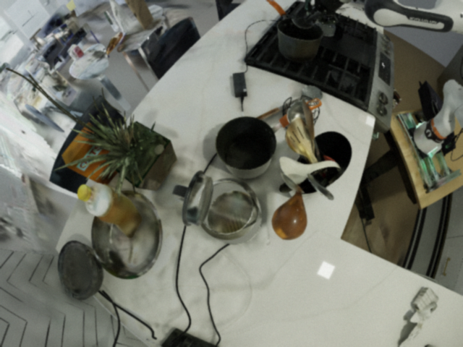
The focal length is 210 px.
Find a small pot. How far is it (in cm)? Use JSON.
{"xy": [258, 143], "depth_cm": 68.6}
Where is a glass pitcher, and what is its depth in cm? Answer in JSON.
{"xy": [228, 210], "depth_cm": 57.2}
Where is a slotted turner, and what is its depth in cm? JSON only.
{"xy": [295, 146], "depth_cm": 43.9}
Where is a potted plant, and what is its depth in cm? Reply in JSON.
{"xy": [132, 158], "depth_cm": 51.1}
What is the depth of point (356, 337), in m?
0.431
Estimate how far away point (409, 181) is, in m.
0.794
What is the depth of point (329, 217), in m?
0.579
